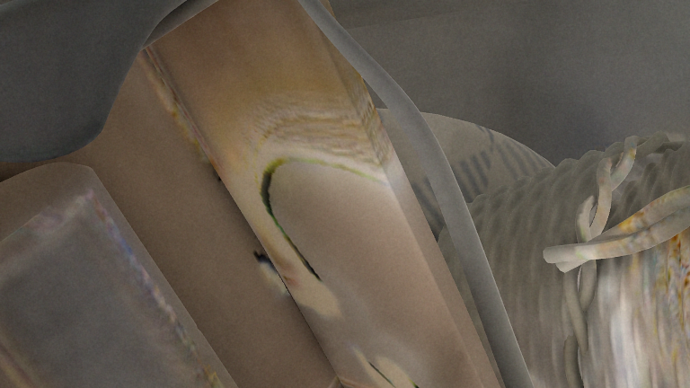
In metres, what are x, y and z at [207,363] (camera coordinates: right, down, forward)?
(-0.032, 0.039, 0.178)

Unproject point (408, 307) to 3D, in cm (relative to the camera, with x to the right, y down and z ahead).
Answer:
(1.7, 3.1, 21.1)

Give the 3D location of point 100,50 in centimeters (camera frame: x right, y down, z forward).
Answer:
(-3.1, -1.8, 9.8)

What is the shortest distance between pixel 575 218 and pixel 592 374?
47 mm

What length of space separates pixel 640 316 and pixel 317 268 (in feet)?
0.31

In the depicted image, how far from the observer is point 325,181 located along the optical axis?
198mm

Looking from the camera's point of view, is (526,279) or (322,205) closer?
(322,205)

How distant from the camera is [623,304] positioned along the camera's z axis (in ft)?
0.73

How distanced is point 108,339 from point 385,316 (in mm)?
91

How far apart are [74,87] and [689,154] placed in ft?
0.66

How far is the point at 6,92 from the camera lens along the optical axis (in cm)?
9.6

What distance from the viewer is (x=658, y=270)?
0.22 m

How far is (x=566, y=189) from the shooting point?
25.7cm

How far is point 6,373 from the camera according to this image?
0.15m

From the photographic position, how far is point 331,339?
0.25m

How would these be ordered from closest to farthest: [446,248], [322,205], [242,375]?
1. [322,205]
2. [242,375]
3. [446,248]

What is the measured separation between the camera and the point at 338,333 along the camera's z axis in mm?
248

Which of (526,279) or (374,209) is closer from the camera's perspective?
(374,209)

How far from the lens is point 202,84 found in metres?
0.20

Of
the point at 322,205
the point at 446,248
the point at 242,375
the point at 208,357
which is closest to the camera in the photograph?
the point at 208,357

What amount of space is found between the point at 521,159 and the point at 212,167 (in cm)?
17.2

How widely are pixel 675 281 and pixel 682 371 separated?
0.02 meters

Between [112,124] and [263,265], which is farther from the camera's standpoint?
[263,265]
